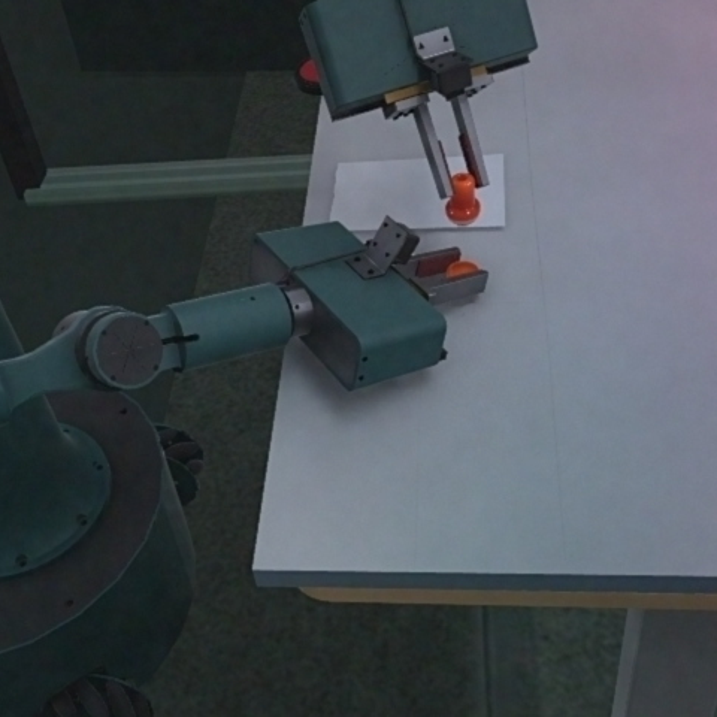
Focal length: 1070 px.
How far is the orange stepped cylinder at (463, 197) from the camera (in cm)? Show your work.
True span ≈ 3.8 cm
Endpoints: (463, 173), (463, 225)
Apparent span = 225 − 173 = 52 px
Distance = focal length × true span ÷ apparent span = 1070 × 3.8 ÷ 52 = 78.2 cm
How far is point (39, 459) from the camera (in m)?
1.25
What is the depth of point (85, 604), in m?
1.24
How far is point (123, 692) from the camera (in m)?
1.30
